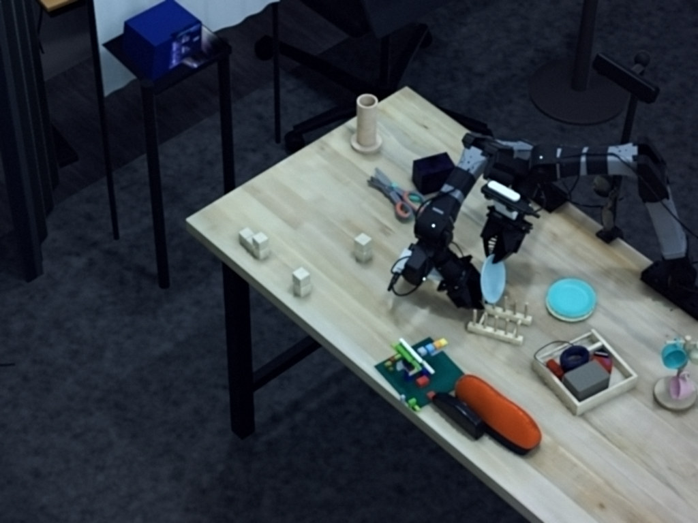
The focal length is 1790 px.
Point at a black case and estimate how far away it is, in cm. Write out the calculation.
Pixel: (469, 422)
Edges: (436, 392), (483, 433)
Apparent span = √((483 − 436)² + (433 − 392)²) = 62 px
Real span ≈ 14.5 cm
Distance from the camera = focal length × real span / apparent span = 1790 × 14.5 / 62 = 418.6 cm
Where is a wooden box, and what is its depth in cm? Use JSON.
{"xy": [621, 380], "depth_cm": 411.7}
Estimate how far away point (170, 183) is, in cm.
577.0
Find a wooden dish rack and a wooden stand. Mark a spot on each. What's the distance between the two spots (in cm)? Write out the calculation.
Wooden dish rack: at (474, 327), depth ≈ 420.7 cm
Wooden stand: at (365, 104), depth ≈ 458.9 cm
Gap in the image plane ≈ 61.0 cm
Depth gap = 458.9 − 420.7 = 38.2 cm
Total distance = √(gap in the image plane² + depth gap²) = √(61.0² + 38.2²) = 72.0 cm
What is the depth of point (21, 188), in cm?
520.0
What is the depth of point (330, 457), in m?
5.02
